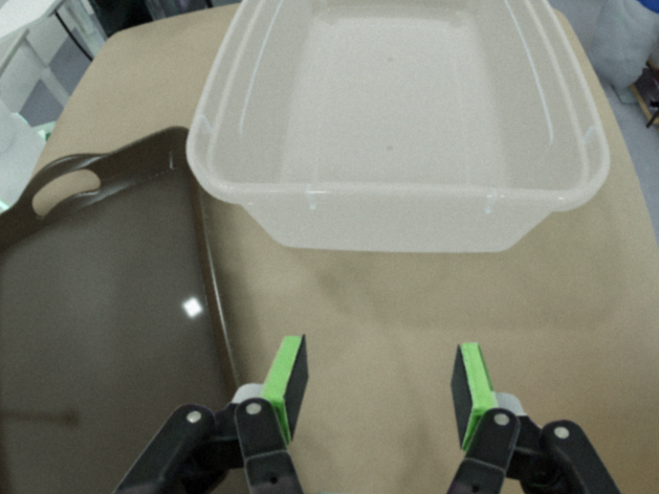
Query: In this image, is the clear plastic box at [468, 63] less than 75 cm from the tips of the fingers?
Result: Yep
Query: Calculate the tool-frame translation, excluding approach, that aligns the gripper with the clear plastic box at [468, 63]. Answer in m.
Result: Right by 0.078 m, then up by 0.129 m
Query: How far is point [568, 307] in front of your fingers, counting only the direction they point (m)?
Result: 0.094 m
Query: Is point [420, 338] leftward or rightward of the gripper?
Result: Right
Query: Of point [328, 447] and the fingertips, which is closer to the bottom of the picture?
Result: Point [328, 447]
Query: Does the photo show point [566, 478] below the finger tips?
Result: Yep
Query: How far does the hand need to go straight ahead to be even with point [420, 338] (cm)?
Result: 7.7 cm
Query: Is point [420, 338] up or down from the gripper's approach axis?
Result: Down
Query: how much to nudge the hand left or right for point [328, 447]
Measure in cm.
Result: Left by 3.1 cm
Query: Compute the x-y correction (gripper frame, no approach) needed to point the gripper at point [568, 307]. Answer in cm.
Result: Right by 12.9 cm, then down by 3.4 cm
